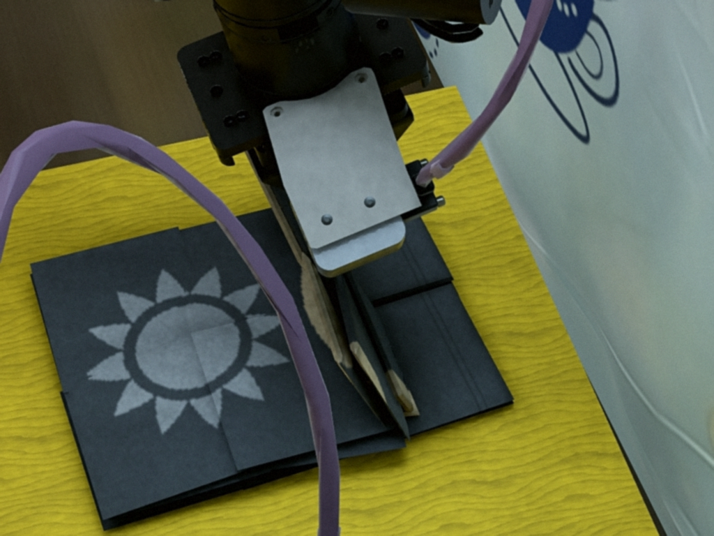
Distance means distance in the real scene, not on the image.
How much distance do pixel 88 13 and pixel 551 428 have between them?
0.48 m

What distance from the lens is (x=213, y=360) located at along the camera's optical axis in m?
0.88

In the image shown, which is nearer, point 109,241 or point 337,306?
point 337,306

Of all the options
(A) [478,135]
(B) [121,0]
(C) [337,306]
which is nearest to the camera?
(A) [478,135]

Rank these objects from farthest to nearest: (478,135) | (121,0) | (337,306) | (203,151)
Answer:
(121,0), (203,151), (337,306), (478,135)

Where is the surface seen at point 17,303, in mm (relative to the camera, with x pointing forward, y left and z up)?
(934, 178, -18)

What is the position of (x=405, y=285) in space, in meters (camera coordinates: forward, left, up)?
(0.937, -0.025, -0.009)

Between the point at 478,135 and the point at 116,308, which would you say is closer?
the point at 478,135

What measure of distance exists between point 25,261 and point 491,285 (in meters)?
0.25

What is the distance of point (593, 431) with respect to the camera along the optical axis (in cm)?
89.7

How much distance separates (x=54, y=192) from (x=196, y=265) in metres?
0.10

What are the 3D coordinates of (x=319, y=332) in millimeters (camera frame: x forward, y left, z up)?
(897, 19, -32)

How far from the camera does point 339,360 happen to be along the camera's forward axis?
814 millimetres

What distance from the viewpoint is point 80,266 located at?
3.044 feet

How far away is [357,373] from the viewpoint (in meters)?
0.84

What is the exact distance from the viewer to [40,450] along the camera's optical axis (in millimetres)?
881

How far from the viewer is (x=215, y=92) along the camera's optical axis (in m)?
0.80

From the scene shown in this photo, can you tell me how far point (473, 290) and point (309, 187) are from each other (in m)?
0.20

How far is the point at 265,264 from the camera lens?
463mm

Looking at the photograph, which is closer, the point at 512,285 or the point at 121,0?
the point at 512,285

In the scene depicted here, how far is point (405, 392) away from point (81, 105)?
0.38 m

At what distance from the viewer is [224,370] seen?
2.889ft

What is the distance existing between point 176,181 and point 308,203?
33.7 cm
